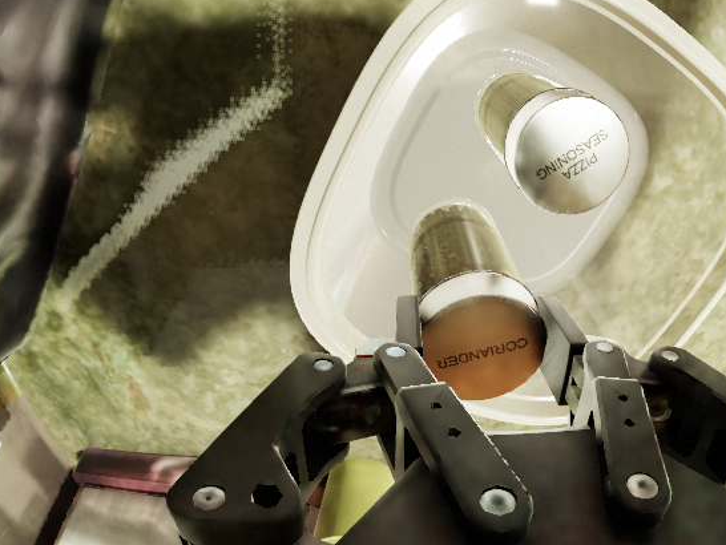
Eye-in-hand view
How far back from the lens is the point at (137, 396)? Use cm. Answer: That's 34.3 centimetres.
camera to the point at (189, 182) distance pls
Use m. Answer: Depth: 0.258 metres.
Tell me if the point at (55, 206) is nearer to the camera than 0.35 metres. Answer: Yes
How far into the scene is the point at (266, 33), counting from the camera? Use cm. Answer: The point at (266, 33) sits about 21.7 centimetres away.
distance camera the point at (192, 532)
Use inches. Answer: Looks like 2.8 inches.
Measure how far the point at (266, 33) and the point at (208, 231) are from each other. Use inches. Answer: About 4.5 inches apart.
